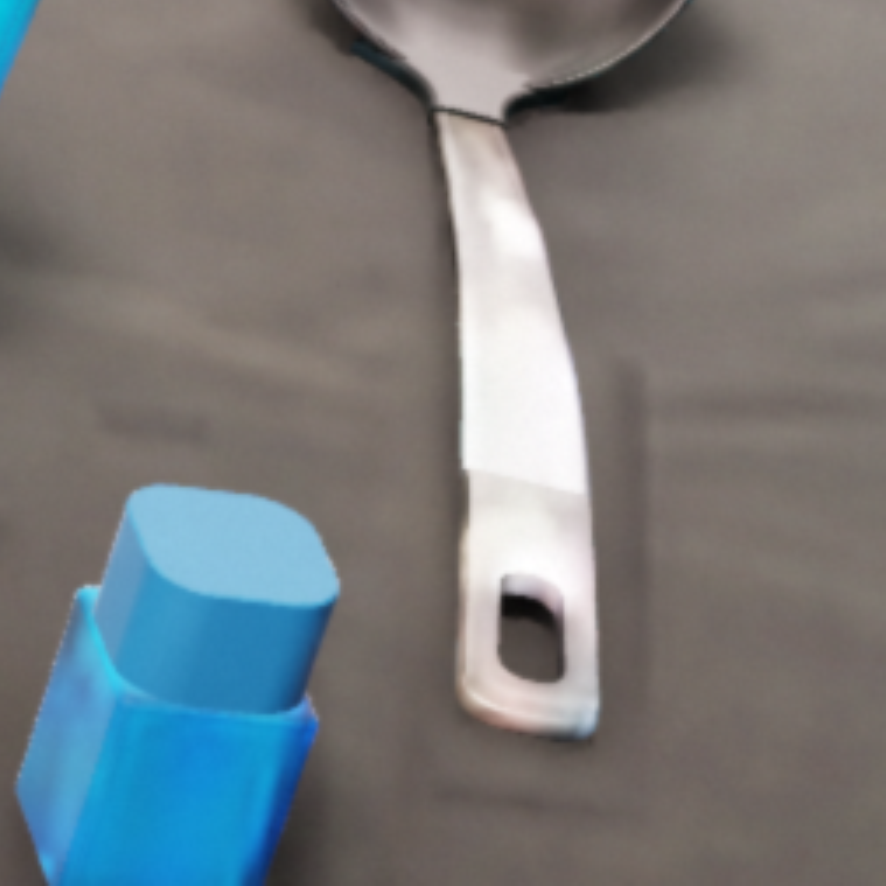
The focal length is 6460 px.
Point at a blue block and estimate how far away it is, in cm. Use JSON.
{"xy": [148, 677], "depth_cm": 93.3}
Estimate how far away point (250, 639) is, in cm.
93.0
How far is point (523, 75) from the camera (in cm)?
123.4
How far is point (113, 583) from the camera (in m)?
0.943
